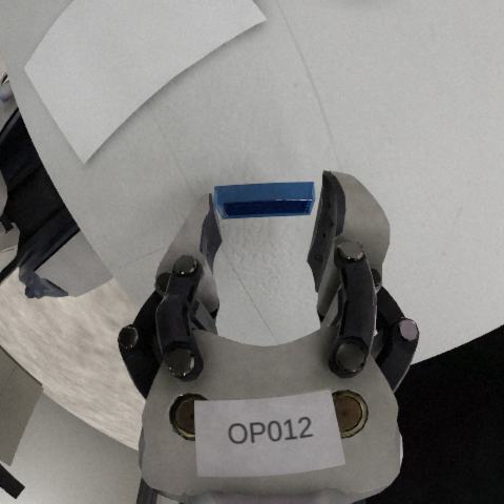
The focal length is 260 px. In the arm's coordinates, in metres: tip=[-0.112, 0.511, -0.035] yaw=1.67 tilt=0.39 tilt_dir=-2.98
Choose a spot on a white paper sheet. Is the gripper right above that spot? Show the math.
White paper sheet: at (78, 82)
Going straight down, the gripper lands at: (266, 179)
Offset right in the image ≈ -0.119 m
Offset up in the image ≈ 0.083 m
Image right, in the arm's axes = (cos(yaw), sin(yaw)) = (cos(1.67), sin(1.67)) = (-0.099, 0.995)
Image up, in the arm's axes = (-sin(yaw), cos(yaw)) = (-0.995, -0.099)
Move = offset right × image right + offset up × image up = -0.119 × (-0.099, 0.995) + 0.083 × (-0.995, -0.099) = (-0.071, -0.127) m
New position = tip + move = (-0.112, 0.511) + (-0.071, -0.127) = (-0.183, 0.384) m
Length of the move = √((-0.071)² + (-0.127)²) = 0.145 m
Lined up (within 0.02 m)? 0.145 ≥ 0.02, so no
